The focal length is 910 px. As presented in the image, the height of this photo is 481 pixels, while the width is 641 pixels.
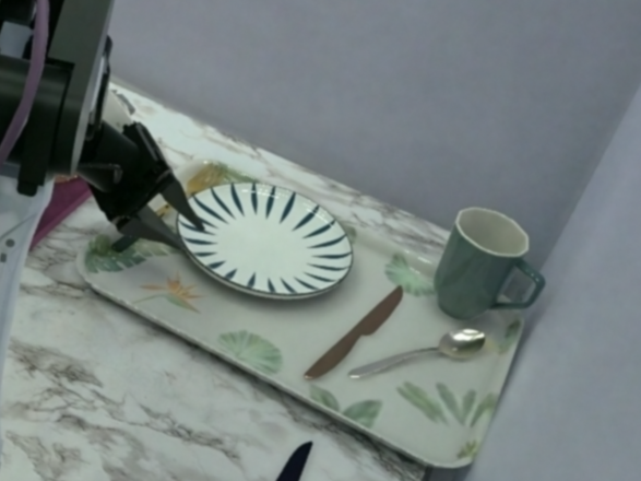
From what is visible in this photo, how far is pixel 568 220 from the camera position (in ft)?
3.816

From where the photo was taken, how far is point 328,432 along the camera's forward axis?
0.878 metres

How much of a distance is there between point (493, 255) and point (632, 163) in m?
0.200

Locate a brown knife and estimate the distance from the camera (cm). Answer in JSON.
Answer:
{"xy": [329, 356], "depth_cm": 94.5}

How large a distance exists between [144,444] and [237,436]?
0.286 feet

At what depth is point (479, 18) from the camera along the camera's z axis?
1076mm

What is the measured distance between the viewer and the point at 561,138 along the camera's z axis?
111.3 centimetres

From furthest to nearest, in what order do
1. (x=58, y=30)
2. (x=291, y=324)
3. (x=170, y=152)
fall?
1. (x=170, y=152)
2. (x=291, y=324)
3. (x=58, y=30)

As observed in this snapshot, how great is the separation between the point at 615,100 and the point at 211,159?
0.489 meters

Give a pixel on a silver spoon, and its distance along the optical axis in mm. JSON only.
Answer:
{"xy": [467, 344], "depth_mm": 1027}

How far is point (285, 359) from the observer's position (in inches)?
36.70

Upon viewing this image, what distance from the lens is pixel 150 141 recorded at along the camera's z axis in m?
0.910

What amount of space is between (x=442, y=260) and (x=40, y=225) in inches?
17.67

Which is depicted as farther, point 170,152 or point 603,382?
point 170,152

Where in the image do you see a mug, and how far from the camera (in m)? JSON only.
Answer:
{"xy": [477, 233], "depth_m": 1.065}

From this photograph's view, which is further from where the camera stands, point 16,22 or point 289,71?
point 289,71

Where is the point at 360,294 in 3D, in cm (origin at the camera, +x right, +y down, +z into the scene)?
(4.6, 6.1, 104.9)

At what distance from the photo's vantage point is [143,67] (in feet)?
4.193

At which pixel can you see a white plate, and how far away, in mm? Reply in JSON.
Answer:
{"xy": [237, 222], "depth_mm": 1079}

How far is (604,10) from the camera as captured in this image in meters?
1.023

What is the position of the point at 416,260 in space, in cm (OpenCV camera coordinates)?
(11.6, 2.4, 111.4)
